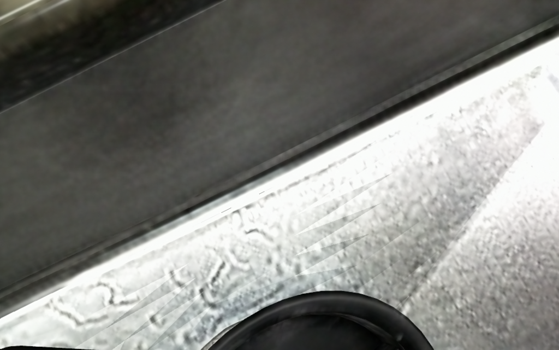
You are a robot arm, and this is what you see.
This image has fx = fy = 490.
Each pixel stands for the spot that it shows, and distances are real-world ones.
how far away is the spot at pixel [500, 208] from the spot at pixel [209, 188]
12.8 centimetres
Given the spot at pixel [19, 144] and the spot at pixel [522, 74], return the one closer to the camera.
the spot at pixel [19, 144]
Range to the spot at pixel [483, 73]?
22.3 centimetres
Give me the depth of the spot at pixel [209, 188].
20.5 centimetres
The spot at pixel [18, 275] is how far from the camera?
19.3 centimetres
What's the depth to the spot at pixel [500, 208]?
21.5 centimetres
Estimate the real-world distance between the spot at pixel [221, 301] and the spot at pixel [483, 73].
15.6 centimetres
